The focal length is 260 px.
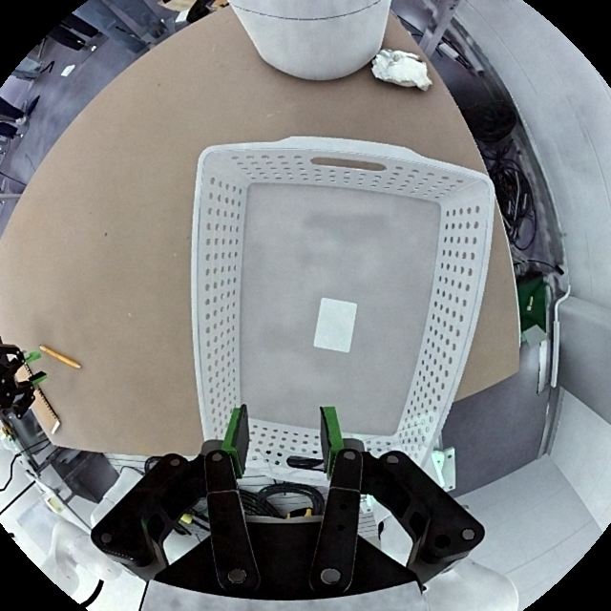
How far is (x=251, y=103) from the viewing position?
209mm

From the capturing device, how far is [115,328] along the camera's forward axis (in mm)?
294

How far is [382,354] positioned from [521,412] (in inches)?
68.98

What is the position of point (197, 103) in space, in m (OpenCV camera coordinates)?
(-0.124, -0.230, 0.213)

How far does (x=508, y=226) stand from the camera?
92.7 centimetres

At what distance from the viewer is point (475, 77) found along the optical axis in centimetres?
77.6

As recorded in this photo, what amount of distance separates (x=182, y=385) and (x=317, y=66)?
1.276ft

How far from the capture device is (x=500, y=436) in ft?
4.021

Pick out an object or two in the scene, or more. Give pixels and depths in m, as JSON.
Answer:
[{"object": "white plastic basket", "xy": [311, 272], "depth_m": 0.242}, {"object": "crumpled paper", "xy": [406, 66], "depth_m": 0.157}]

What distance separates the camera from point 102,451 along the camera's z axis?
1.270 feet

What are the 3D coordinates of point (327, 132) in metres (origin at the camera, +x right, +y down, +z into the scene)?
(0.022, -0.167, 0.210)

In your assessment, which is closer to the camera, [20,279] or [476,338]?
[476,338]

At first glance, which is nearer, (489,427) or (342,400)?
(342,400)

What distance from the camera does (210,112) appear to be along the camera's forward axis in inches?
8.46

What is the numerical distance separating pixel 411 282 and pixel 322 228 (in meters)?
0.099

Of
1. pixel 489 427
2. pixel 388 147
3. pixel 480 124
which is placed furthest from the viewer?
pixel 489 427

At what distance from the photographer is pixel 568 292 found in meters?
0.896

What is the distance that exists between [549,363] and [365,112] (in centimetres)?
179.7
